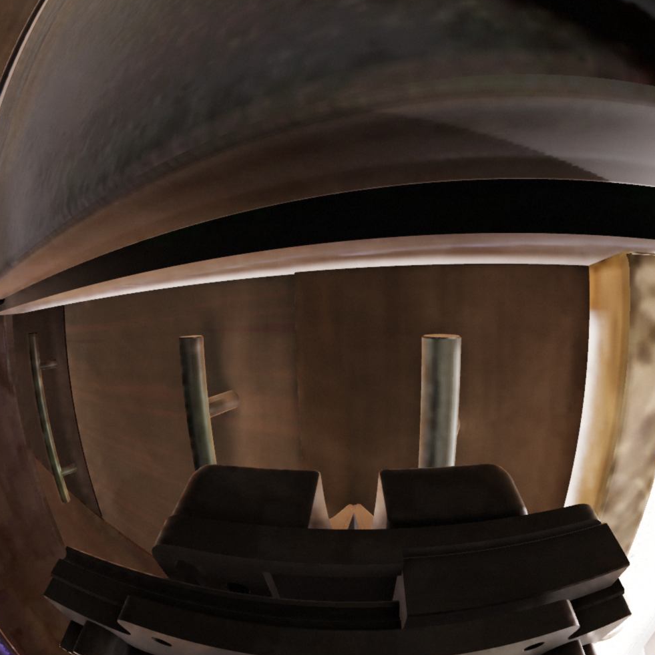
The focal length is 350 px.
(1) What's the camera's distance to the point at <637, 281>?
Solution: 71 millimeters
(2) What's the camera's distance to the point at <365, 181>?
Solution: 77 millimeters
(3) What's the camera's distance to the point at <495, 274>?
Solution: 114 millimeters
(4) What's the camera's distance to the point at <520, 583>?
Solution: 26 millimeters
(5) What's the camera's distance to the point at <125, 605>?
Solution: 24 millimeters
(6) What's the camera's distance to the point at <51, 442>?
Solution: 292 millimeters
